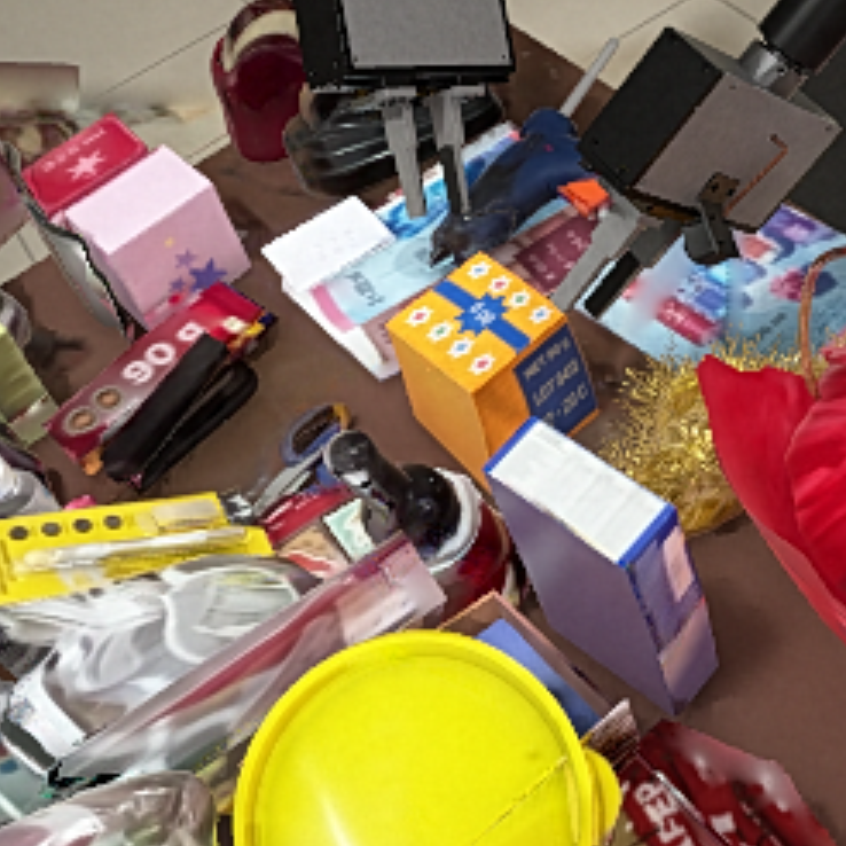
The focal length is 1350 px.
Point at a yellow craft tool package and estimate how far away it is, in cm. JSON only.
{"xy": [80, 541], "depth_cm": 88.7}
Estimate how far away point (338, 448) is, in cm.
74.0
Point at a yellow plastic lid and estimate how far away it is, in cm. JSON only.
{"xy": [342, 775], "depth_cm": 68.2}
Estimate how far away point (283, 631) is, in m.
0.749
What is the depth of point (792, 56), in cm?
72.8
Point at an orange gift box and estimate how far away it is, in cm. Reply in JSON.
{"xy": [452, 417], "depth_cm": 90.2}
